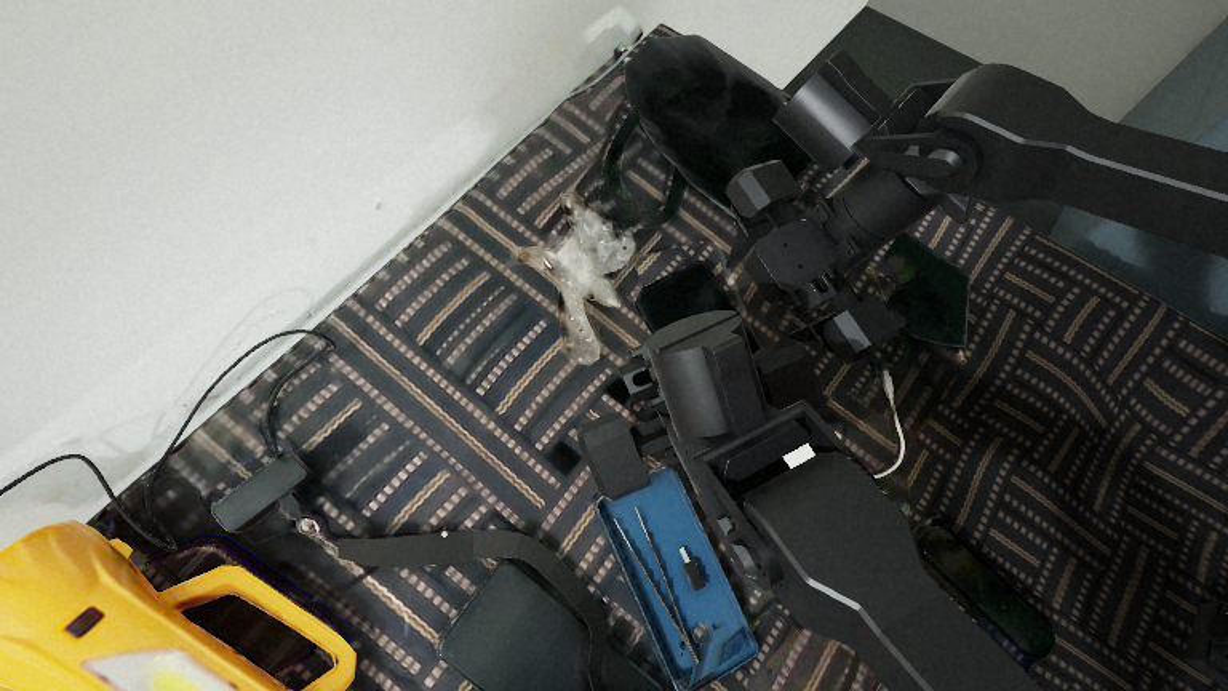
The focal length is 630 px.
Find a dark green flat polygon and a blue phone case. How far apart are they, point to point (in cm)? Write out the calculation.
Dark green flat polygon: at (931, 299), depth ≈ 63.0 cm
Blue phone case: at (678, 517), depth ≈ 55.5 cm
Difference across the image ≈ 32.7 cm
Depth difference = 63.0 − 55.5 = 7.5 cm
Total distance = √(difference across the image² + depth difference²) = √(32.7² + 7.5²) = 33.5 cm
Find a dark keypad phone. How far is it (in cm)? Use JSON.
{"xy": [972, 589], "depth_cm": 54.8}
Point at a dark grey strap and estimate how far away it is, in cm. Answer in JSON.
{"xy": [379, 552], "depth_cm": 49.7}
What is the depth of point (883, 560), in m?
0.285
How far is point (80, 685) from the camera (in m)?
0.380
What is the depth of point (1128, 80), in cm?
134.0
